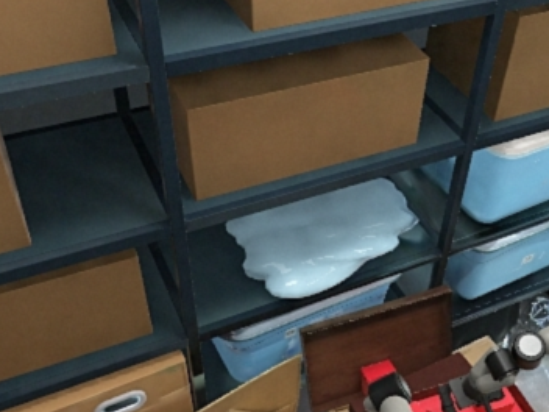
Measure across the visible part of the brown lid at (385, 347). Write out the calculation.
Real size ≈ 40.6 cm
Endpoints: (304, 372), (452, 328)
Size in pixels = √((452 − 304)² + (372 − 328)²) = 154 px
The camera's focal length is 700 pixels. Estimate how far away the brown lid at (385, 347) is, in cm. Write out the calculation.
Distance = focal length × real size / size in pixels = 700 × 40.6 / 154 = 184.5 cm
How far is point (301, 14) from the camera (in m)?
1.141
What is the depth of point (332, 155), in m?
1.383
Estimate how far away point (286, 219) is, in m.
1.632
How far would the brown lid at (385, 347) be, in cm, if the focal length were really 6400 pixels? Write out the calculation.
Distance = focal length × real size / size in pixels = 6400 × 40.6 / 154 = 1687.3 cm
